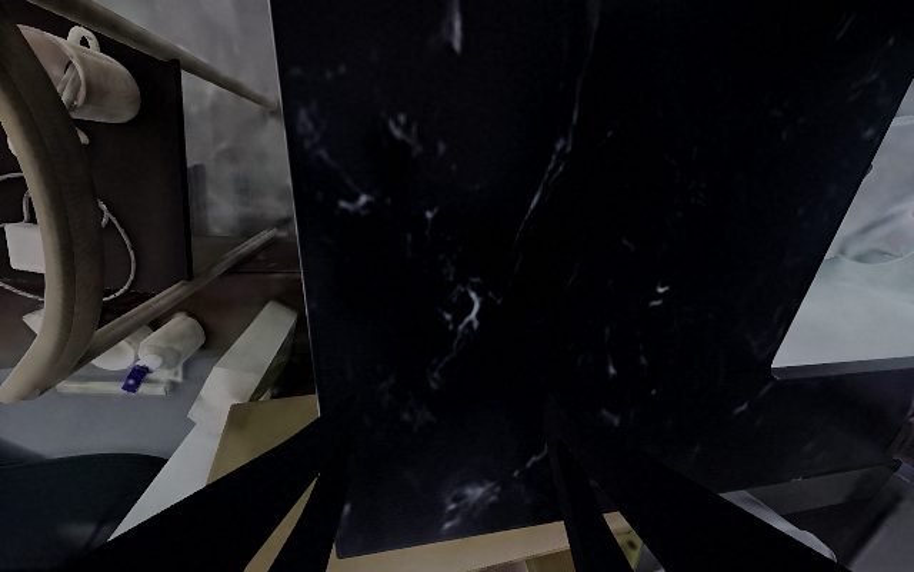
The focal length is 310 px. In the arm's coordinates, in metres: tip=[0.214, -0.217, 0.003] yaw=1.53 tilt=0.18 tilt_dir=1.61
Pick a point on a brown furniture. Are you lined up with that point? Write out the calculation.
Brown furniture: pixel (54, 156)
Where the gripper would land: (435, 335)
Gap right in the picture ~ -0.266 m
Gap up in the picture ~ 0.074 m
Picture right, in the arm's axes = (cos(yaw), sin(yaw)) = (cos(1.53), sin(1.53)) = (0.041, 0.999)
Picture up, in the arm's axes = (-sin(yaw), cos(yaw)) = (-0.999, 0.041)
Move = gap right * picture right + gap up * picture up = -0.266 * (0.041, 0.999) + 0.074 * (-0.999, 0.041) = (-0.085, -0.263) m
New position = tip + move = (0.214, -0.217) + (-0.085, -0.263) = (0.129, -0.480) m
Length of the move = sqrt((-0.085)**2 + (-0.263)**2) = 0.276 m
Lined up (within 0.02 m)? 0.276 >= 0.02, so no
